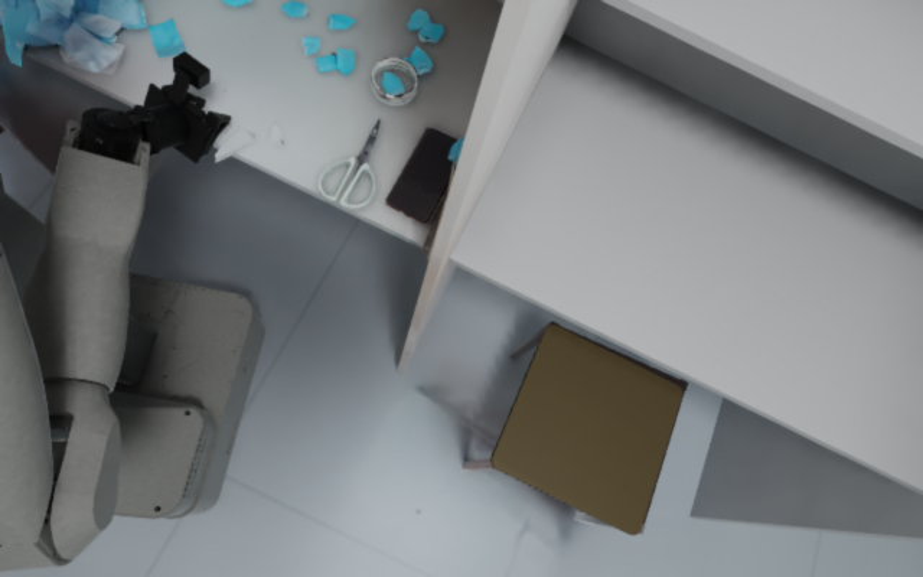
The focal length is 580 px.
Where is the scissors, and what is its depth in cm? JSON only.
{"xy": [361, 166], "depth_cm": 98.2}
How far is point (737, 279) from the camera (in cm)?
104.0
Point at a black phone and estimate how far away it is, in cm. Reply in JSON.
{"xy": [417, 195], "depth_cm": 98.1}
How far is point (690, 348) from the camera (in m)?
0.983
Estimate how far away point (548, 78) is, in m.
1.115
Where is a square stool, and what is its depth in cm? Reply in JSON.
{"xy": [596, 453], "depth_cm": 127.3}
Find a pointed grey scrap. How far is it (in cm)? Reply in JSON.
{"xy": [237, 142], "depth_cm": 97.0}
